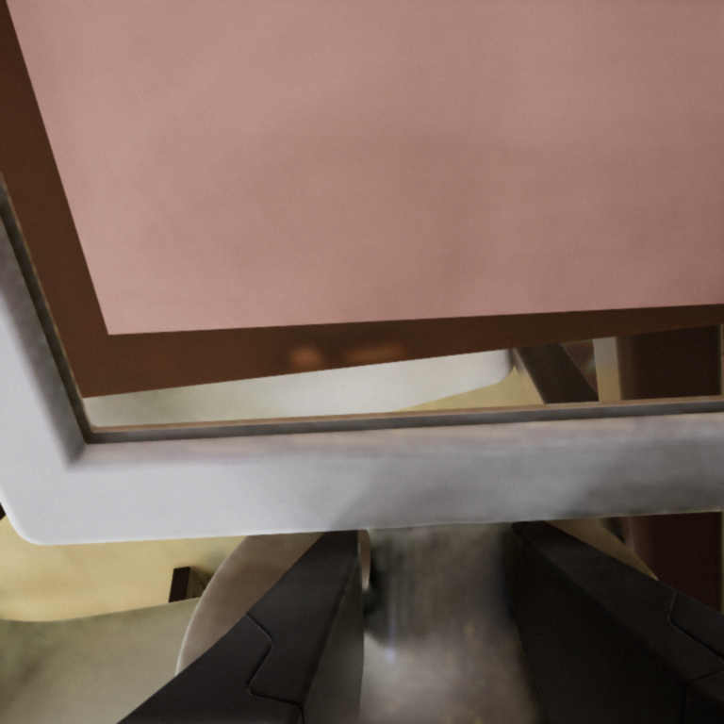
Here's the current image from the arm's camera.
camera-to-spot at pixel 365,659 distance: 9.8 centimeters
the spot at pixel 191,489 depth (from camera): 8.1 centimeters
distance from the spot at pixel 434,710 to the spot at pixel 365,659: 1.2 centimeters
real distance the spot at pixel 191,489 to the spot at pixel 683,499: 6.5 centimeters
